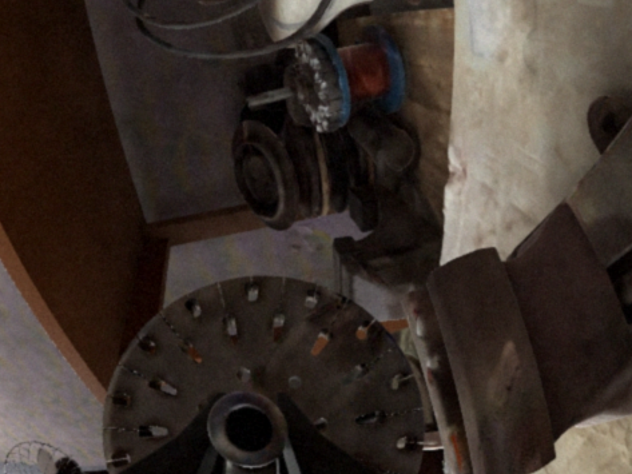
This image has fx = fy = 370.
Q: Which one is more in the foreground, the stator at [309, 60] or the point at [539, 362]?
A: the point at [539, 362]
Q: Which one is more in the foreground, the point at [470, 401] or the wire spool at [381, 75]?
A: the point at [470, 401]
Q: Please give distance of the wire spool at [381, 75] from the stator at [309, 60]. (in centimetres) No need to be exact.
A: about 11 cm
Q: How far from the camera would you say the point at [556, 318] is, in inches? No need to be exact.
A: about 6 in
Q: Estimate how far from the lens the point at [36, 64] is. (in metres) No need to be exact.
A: about 0.37 m
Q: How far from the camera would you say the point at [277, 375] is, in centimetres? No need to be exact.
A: about 16 cm
